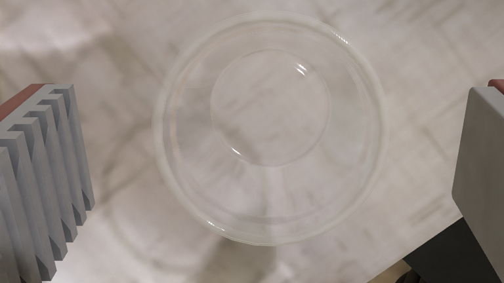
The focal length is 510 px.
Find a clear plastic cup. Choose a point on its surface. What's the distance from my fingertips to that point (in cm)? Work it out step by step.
Where the fingertips would meet: at (269, 144), depth ≈ 7.6 cm
Clear plastic cup: at (245, 114), depth ≈ 13.4 cm
Forward = object depth − fingertip depth = 13.4 − 7.6 = 5.8 cm
Right of the fingertips ≈ -0.4 cm
Down from the fingertips ≈ -0.7 cm
Straight-line distance = √(forward² + right² + down²) = √(5.8² + (-0.4)² + (-0.7)²) = 5.9 cm
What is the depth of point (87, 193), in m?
0.08
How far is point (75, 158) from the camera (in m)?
0.07
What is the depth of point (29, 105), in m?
0.07
